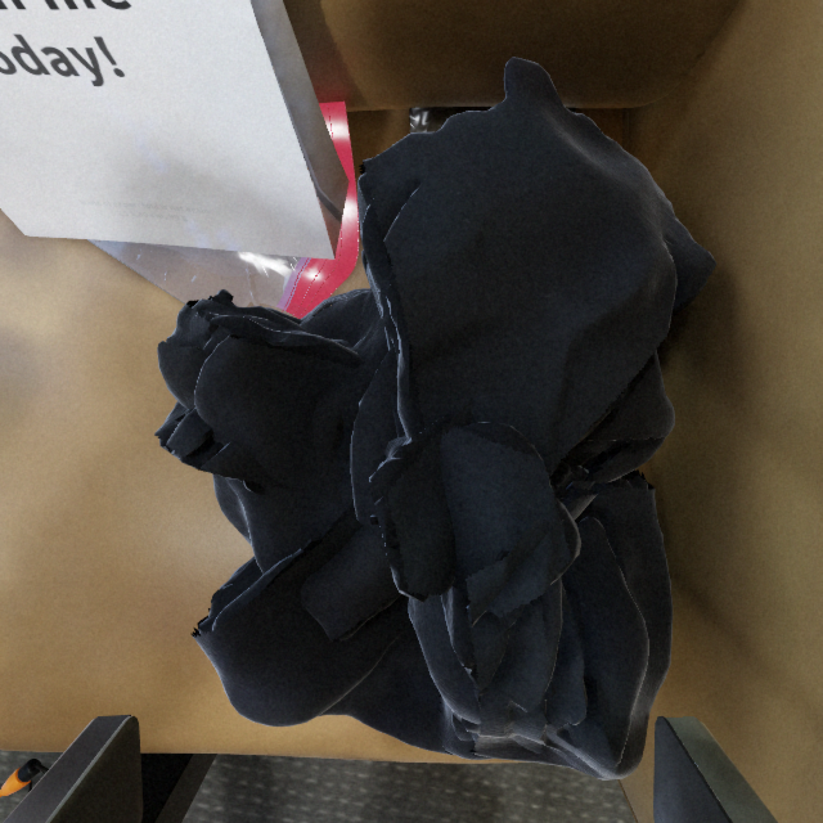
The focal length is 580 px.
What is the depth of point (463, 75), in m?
0.34
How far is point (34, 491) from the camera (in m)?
0.40
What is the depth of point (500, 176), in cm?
23.6
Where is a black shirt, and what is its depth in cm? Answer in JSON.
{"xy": [479, 444], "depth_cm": 20.2}
